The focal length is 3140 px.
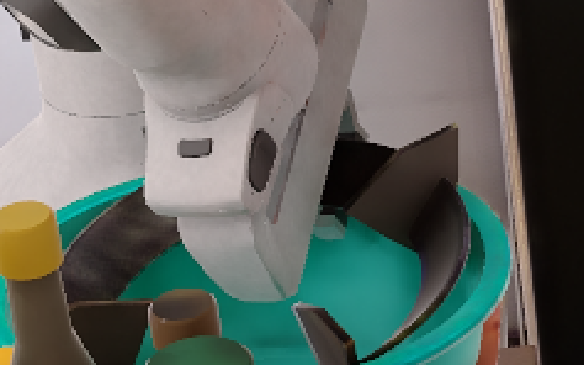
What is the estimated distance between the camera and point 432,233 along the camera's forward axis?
1712 millimetres

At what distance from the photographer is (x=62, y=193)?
202.7 cm

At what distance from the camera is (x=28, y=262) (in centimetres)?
130.9

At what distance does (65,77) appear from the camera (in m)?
1.994

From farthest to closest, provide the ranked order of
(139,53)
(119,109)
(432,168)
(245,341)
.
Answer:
(119,109), (245,341), (432,168), (139,53)

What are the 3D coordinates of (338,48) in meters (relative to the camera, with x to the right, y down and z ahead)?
(0.026, -0.075, 1.763)

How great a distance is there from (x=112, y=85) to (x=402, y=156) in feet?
1.086

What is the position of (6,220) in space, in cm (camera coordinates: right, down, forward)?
(-11.9, 1.6, 131.2)

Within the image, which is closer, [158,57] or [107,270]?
[158,57]

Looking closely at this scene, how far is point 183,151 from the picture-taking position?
1666 mm

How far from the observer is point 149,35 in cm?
160.0

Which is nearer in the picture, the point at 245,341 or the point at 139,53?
the point at 139,53

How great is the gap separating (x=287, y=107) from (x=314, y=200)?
0.083 meters

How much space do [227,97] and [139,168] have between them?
1.217ft

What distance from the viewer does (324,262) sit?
1.819 m

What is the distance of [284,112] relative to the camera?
167.0 centimetres

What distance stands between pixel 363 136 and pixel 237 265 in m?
0.151

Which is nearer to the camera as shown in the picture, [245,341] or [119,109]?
[245,341]

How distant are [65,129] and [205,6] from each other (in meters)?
0.429

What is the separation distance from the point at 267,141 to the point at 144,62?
0.085 metres

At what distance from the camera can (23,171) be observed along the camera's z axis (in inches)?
80.47

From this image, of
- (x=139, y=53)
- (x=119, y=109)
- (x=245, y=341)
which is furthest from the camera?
(x=119, y=109)

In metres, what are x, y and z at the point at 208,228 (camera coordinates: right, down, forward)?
(-0.045, 0.024, 1.681)
